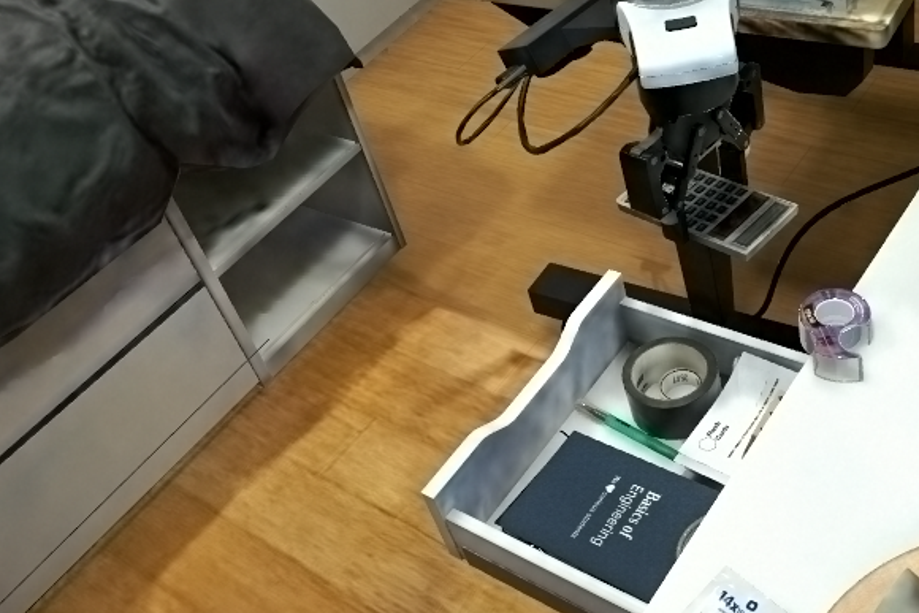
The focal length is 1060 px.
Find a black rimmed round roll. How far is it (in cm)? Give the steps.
Pixel: (653, 363)
Edges: (627, 399), (719, 376)
Size in pixels = √((719 - 627)² + (399 - 376)²) = 95 px
Actual size ≈ 9.4 cm
Depth = focal length · actual size / size in pixels = 1060 · 9.4 / 95 = 104.9 cm
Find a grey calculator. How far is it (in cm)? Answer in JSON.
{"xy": [750, 222], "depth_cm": 81.9}
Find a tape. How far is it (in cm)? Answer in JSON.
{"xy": [821, 312], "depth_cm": 80.1}
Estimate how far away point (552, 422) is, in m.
1.10
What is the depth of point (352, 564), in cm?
163.6
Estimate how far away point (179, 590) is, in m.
1.66
